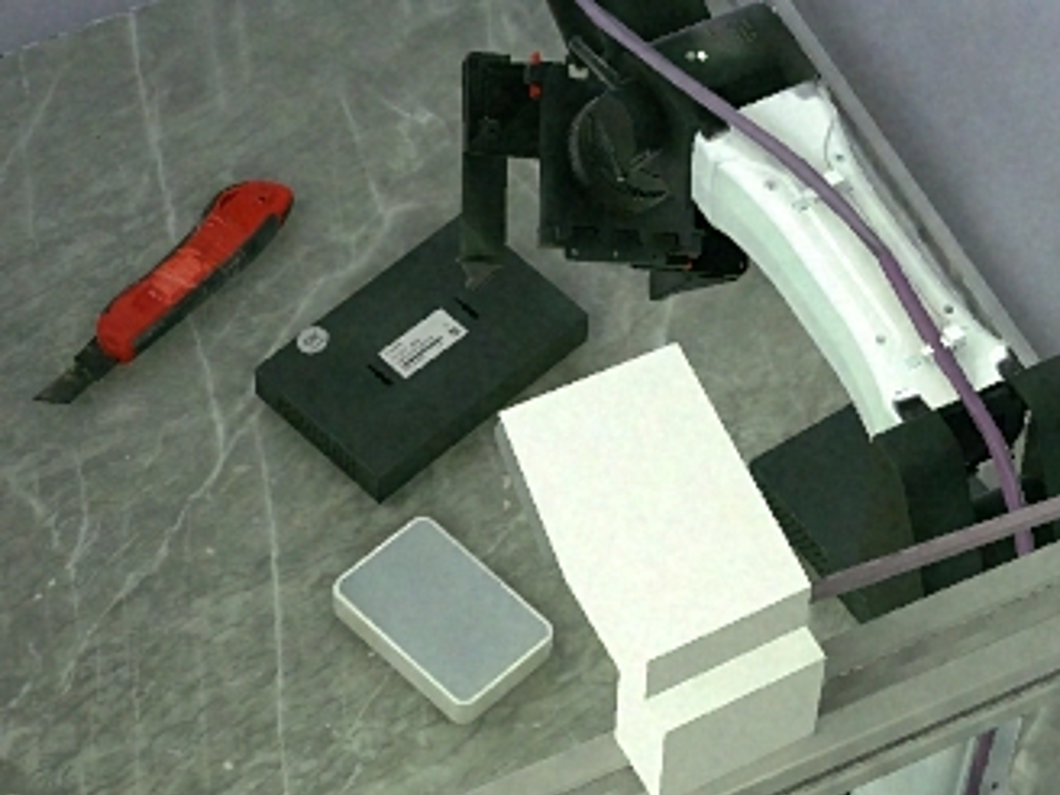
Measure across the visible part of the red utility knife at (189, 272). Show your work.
Actual size ≈ 17.9 cm
Opposite edges: (63, 403), (276, 184)
Size in the image = √((276 − 63)² + (403 − 184)²) = 305 px
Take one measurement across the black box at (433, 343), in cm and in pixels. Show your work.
Actual size ≈ 16.3 cm
Opposite edges: (309, 442), (532, 265)
Size in the image = √((532 − 309)² + (442 − 265)²) = 285 px
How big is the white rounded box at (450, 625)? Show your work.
Actual size ≈ 10.7 cm
Opposite edges: (369, 552), (515, 684)
Size in the image = √((515 − 369)² + (684 − 552)²) = 197 px
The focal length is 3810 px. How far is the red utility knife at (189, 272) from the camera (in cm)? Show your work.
Distance from the camera = focal length × actual size ÷ size in the image = 3810 × 17.9 ÷ 305 = 223.6 cm
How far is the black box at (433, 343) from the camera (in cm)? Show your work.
Distance from the camera = focal length × actual size ÷ size in the image = 3810 × 16.3 ÷ 285 = 217.9 cm
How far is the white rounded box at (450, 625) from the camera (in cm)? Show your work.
Distance from the camera = focal length × actual size ÷ size in the image = 3810 × 10.7 ÷ 197 = 206.9 cm
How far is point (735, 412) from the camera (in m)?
2.121
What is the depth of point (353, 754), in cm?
199.3
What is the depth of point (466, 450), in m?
2.094
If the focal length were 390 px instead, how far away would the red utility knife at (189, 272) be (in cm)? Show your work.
Distance from the camera = focal length × actual size ÷ size in the image = 390 × 17.9 ÷ 305 = 22.9 cm
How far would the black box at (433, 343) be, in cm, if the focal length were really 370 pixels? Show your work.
Distance from the camera = focal length × actual size ÷ size in the image = 370 × 16.3 ÷ 285 = 21.2 cm
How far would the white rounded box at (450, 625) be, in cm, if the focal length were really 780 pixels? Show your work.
Distance from the camera = focal length × actual size ÷ size in the image = 780 × 10.7 ÷ 197 = 42.4 cm
